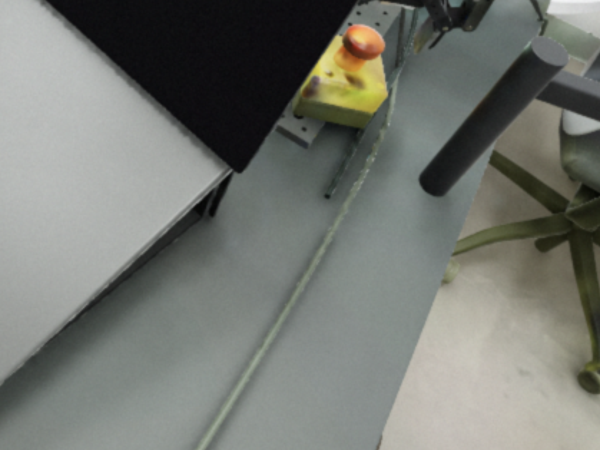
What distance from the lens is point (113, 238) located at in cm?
44.4

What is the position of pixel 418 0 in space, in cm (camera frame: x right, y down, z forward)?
(9.4, -18.4, 55.8)

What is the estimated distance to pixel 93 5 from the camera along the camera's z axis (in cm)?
46.8

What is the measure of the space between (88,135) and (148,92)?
2.11 inches

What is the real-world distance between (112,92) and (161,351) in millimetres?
199

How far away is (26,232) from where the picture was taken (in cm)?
43.6

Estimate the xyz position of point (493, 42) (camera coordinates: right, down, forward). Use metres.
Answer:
(0.230, -0.225, 0.850)

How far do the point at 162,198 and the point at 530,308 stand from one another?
1480mm

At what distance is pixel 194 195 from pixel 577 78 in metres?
0.326

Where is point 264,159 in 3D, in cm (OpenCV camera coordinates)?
(-3.7, -6.3, 64.0)

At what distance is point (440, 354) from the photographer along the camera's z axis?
1619mm

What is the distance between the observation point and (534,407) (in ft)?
5.355

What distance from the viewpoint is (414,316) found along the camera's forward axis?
1.994 ft

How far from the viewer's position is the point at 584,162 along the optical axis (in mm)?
1399

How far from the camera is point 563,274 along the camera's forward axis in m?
1.868

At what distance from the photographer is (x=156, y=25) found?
17.65 inches
